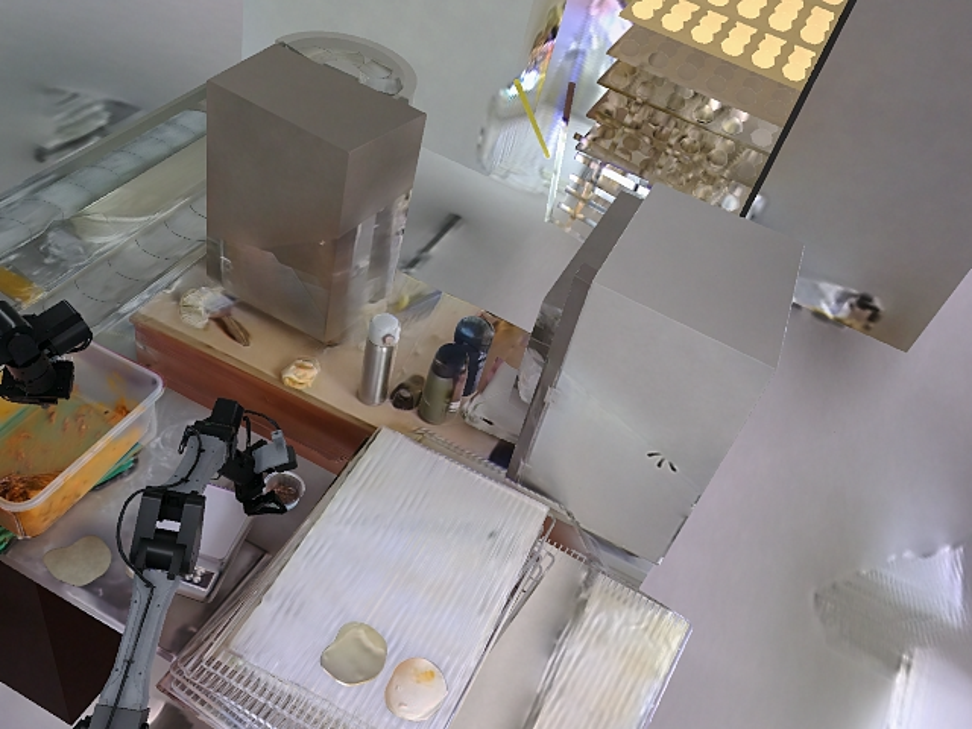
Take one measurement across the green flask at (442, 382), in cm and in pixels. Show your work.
Real size ~ 8.3 cm
Endpoints: (426, 378), (464, 388)
Apparent size = sqrt((464 - 426)**2 + (388 - 378)**2) = 39 px
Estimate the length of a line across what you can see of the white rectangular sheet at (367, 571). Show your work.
Real size ~ 38.3 cm
Endpoints: (300, 538), (491, 632)
Apparent size = sqrt((491 - 300)**2 + (632 - 538)**2) = 213 px
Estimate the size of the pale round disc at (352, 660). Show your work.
Real size ~ 10.8 cm
Endpoints: (337, 681), (375, 630)
Apparent size = sqrt((375 - 337)**2 + (681 - 630)**2) = 64 px
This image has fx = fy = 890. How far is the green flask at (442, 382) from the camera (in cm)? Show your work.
Distance from the camera = focal length * real size / apparent size = 890 * 8.3 / 39 = 189.4 cm
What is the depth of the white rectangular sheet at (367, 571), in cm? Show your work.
Distance from the camera = focal length * real size / apparent size = 890 * 38.3 / 213 = 160.0 cm
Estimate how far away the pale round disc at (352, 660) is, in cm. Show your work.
Distance from the camera = focal length * real size / apparent size = 890 * 10.8 / 64 = 150.2 cm
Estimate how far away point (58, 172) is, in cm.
229.0
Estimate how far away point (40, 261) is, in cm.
204.4
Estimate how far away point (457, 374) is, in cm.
184.2
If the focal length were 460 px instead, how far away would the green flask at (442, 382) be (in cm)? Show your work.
Distance from the camera = focal length * real size / apparent size = 460 * 8.3 / 39 = 97.9 cm
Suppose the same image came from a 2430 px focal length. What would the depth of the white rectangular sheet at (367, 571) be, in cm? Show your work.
Distance from the camera = focal length * real size / apparent size = 2430 * 38.3 / 213 = 436.9 cm
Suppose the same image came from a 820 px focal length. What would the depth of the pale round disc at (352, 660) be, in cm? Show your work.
Distance from the camera = focal length * real size / apparent size = 820 * 10.8 / 64 = 138.4 cm
